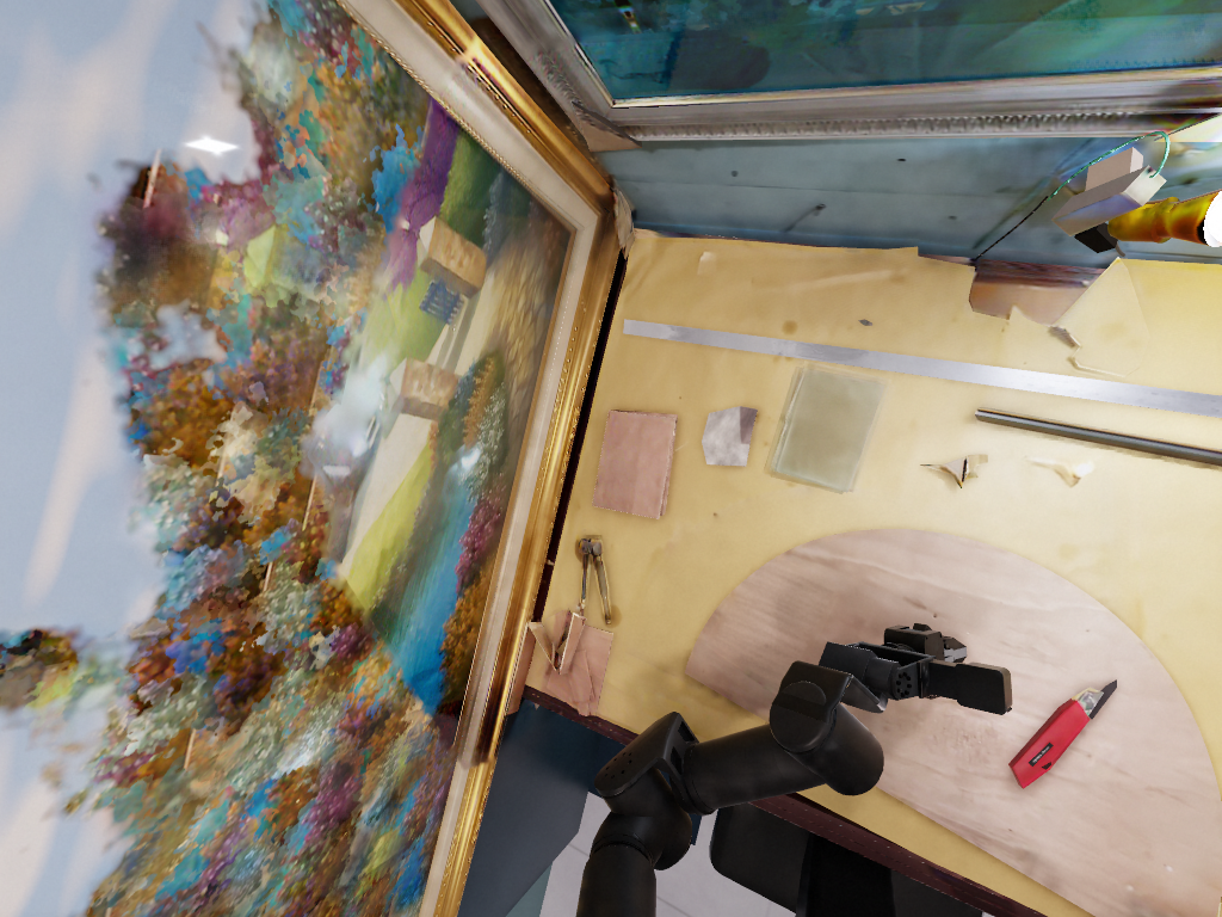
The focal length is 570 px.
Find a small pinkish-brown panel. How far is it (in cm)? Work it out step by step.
Position in the image: (624, 454)
Opposite edges: (625, 512), (642, 414)
Apparent size = √((642 − 625)² + (512 − 414)²) = 99 px
Physical size ≈ 17.5 cm
Depth = focal length × physical size ÷ apparent size = 570 × 17.5 ÷ 99 = 100.8 cm
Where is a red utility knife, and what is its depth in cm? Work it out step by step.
Position in the image: (1031, 767)
Opposite edges: (1016, 780), (1096, 690)
Apparent size = √((1096 − 1016)² + (780 − 690)²) = 120 px
Physical size ≈ 15.7 cm
Depth = focal length × physical size ÷ apparent size = 570 × 15.7 ÷ 120 = 74.6 cm
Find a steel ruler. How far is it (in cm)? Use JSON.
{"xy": [1082, 388], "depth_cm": 77.6}
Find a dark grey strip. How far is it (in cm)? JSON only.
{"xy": [993, 416], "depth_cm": 79.8}
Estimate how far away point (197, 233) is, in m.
0.464
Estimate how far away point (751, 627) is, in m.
0.907
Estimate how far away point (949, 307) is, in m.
0.852
